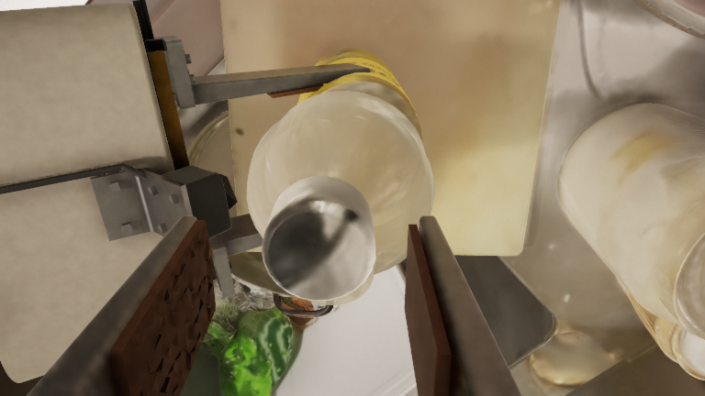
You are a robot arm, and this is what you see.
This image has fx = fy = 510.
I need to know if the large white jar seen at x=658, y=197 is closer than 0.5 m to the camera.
Yes.
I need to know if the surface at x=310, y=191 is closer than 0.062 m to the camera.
No.
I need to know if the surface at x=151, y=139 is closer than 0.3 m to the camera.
Yes.
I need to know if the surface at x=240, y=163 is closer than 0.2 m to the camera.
No.
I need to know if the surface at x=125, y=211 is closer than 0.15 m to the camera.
No.
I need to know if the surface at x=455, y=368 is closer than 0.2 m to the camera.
Yes.
